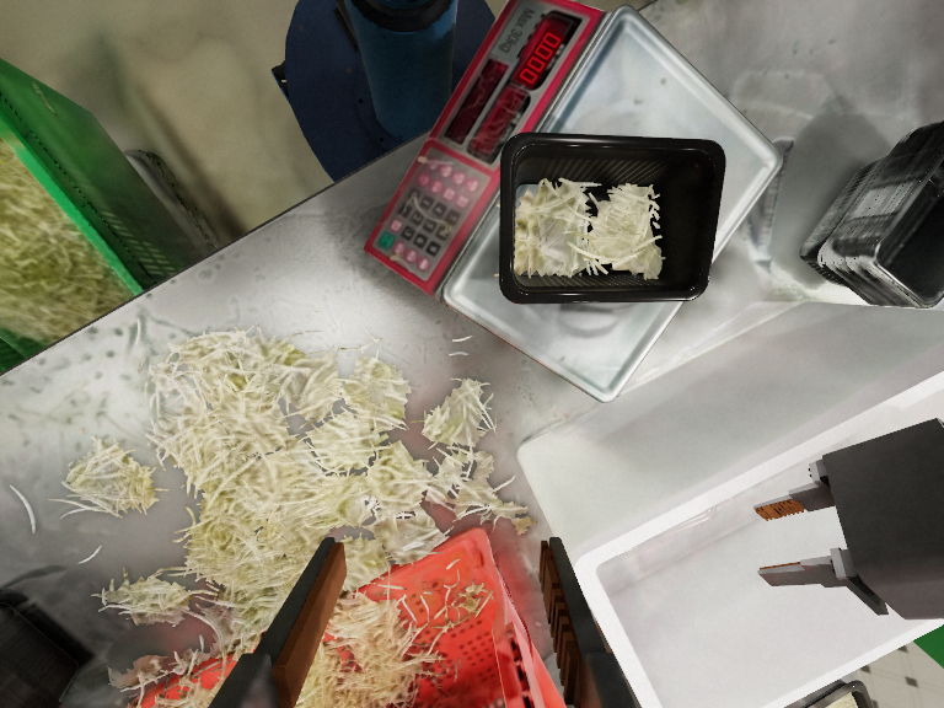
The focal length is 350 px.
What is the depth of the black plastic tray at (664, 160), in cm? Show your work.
Real span ≈ 18.3 cm
Opposite edges: (499, 217), (717, 222)
Apparent span = sqrt((717 - 499)^2 + (222 - 217)^2) = 218 px
Depth = focal length * real span / apparent span = 350 * 18.3 / 218 = 29.4 cm
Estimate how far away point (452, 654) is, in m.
0.541
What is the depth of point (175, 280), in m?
0.390
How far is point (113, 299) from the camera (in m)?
0.695
